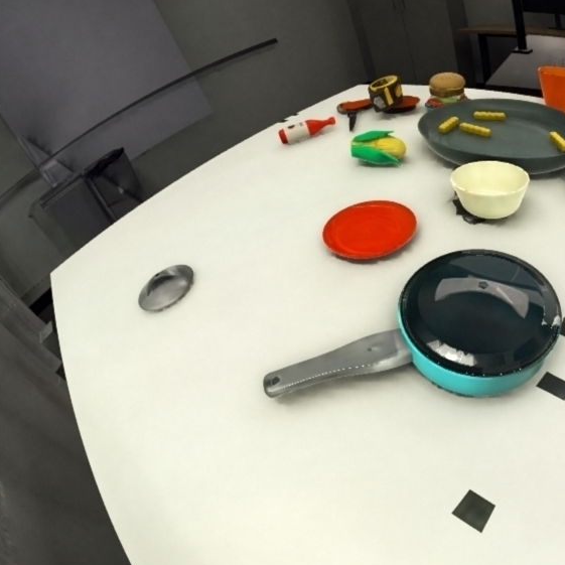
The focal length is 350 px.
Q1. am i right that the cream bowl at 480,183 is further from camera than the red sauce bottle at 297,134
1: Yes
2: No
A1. 2

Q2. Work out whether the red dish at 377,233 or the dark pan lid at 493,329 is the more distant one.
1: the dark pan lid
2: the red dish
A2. 2

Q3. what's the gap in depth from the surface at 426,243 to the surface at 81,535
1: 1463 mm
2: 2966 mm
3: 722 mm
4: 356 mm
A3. 4

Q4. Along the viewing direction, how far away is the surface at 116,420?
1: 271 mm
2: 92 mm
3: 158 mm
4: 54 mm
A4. 1

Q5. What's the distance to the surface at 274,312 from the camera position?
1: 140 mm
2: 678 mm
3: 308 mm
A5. 3

